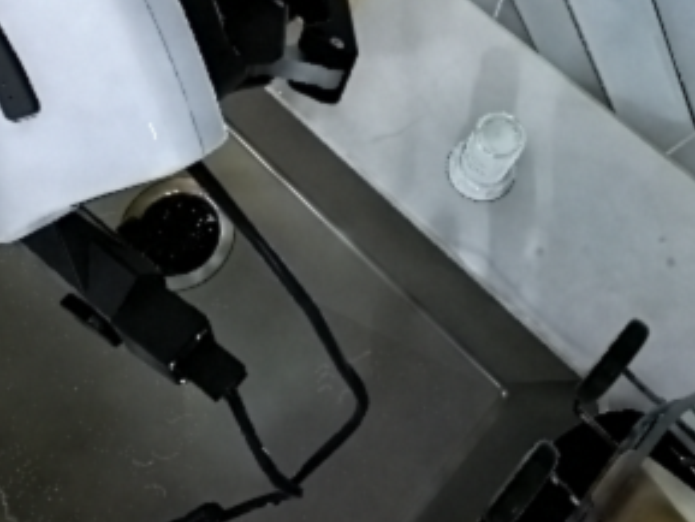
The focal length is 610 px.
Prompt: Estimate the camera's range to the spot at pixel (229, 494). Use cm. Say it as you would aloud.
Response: sixty centimetres

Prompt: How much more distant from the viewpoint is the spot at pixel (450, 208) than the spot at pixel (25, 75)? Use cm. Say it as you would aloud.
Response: twenty-six centimetres

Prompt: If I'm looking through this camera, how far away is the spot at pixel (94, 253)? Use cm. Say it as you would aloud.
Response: twenty-two centimetres

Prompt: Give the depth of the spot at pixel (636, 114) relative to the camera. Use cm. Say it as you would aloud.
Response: thirty-eight centimetres

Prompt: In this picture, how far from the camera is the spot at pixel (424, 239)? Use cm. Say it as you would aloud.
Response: forty-two centimetres

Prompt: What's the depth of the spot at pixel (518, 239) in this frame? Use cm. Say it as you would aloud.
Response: thirty-eight centimetres

